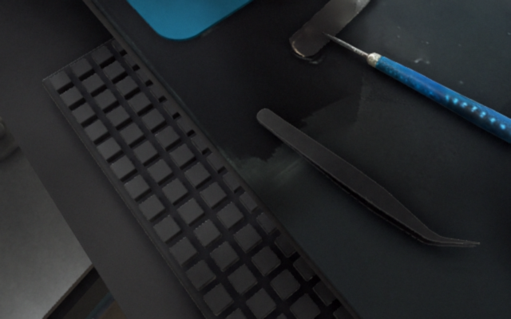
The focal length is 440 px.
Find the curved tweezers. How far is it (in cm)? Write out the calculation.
Pixel: (364, 185)
Edges: (257, 120), (455, 246)
Apparent span = sqrt((455 - 257)^2 + (246 - 120)^2) = 235 px
Physical span ≈ 10.7 cm
Distance from the camera = focal length * physical span / apparent span = 440 * 10.7 / 235 = 20.0 cm
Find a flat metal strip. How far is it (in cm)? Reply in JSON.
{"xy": [306, 34], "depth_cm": 24.4}
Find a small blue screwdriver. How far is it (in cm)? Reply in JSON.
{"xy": [494, 120], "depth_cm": 20.9}
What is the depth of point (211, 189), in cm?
30.2
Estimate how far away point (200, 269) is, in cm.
28.0
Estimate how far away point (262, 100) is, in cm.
23.1
